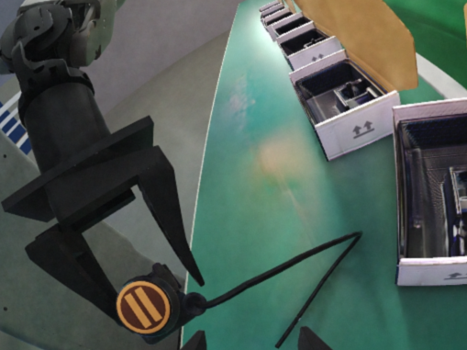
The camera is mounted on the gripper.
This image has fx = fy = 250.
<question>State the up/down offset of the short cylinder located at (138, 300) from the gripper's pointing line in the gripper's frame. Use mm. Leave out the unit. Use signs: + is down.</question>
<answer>-11</answer>
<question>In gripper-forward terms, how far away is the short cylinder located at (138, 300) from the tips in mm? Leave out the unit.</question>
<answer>10</answer>
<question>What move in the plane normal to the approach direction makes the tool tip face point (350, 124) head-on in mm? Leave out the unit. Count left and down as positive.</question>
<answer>(-120, -97)</answer>
